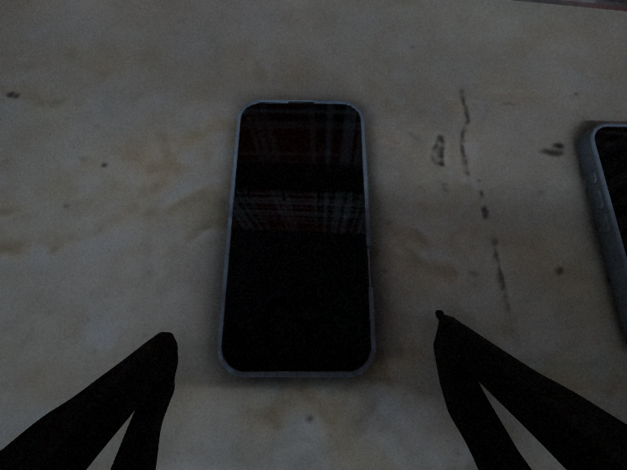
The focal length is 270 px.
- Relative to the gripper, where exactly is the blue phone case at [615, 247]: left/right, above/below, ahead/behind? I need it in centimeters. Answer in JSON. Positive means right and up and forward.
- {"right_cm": 17.2, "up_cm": 0.2, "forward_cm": 5.5}
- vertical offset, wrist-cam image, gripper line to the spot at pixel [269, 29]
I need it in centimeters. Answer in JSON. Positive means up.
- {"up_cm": 11.3}
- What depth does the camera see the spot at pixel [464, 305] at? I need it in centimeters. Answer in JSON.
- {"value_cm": 14.8}
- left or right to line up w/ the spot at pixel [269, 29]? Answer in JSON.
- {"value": "left"}
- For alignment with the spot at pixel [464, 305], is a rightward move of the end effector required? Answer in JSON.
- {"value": true}
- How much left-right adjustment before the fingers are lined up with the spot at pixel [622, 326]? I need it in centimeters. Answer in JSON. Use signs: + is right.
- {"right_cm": 17.1}
